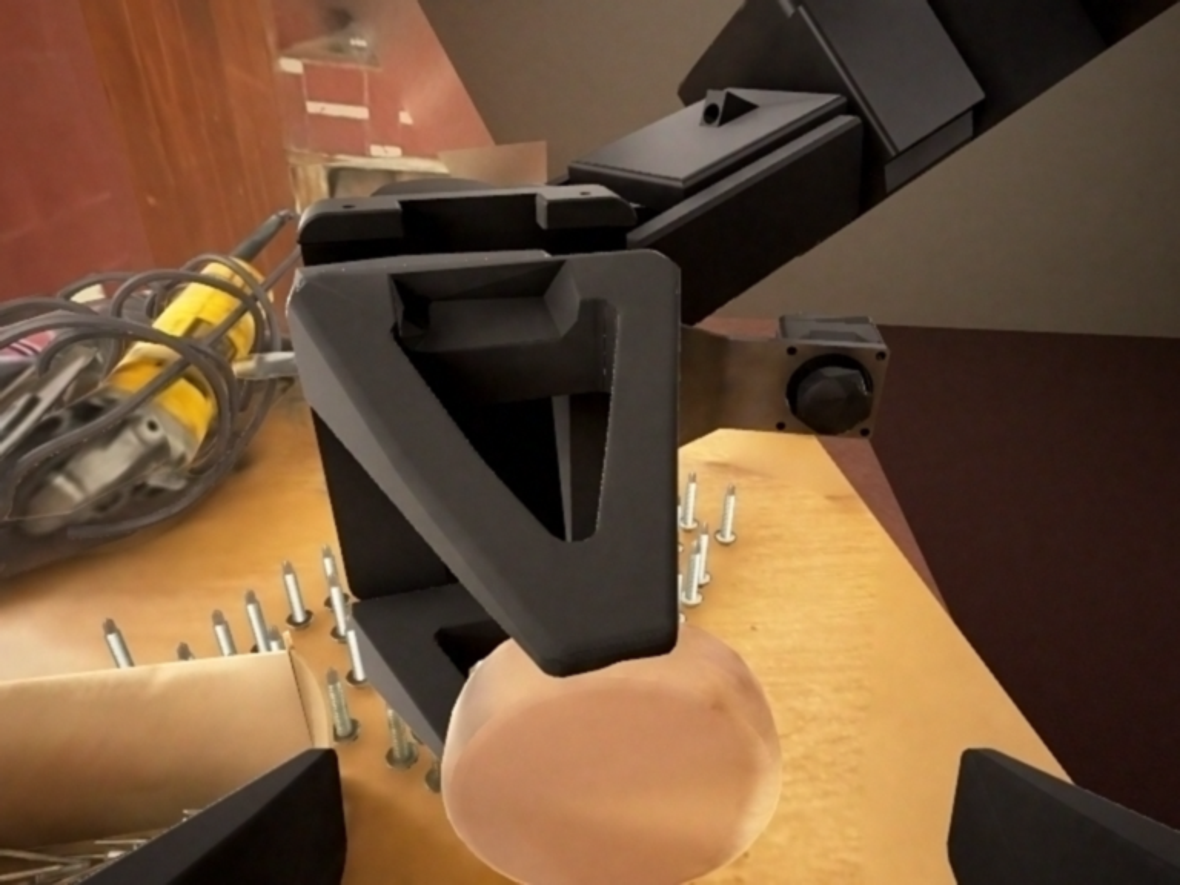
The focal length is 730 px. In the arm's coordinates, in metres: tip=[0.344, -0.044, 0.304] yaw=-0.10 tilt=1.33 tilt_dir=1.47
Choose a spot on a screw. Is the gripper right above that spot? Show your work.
Screw: pixel (403, 756)
Going straight down, the gripper lands: below the picture
Error right in the picture ~ -0.084 m
Error up in the picture ~ 0.152 m
Picture right, in the arm's axes = (cos(yaw), sin(yaw)) = (cos(-0.10), sin(-0.10)) = (0.995, -0.100)
Picture up, in the arm's axes = (-sin(yaw), cos(yaw)) = (0.100, 0.995)
Move = error right * picture right + error up * picture up = -0.084 * (0.995, -0.100) + 0.152 * (0.100, 0.995) = (-0.068, 0.160) m
Target = tip + move = (0.344, -0.044) + (-0.068, 0.160) = (0.276, 0.116) m
Length of the move = sqrt((-0.068)**2 + 0.160**2) = 0.174 m
Lined up (within 0.02 m)? 0.174 >= 0.02, so no
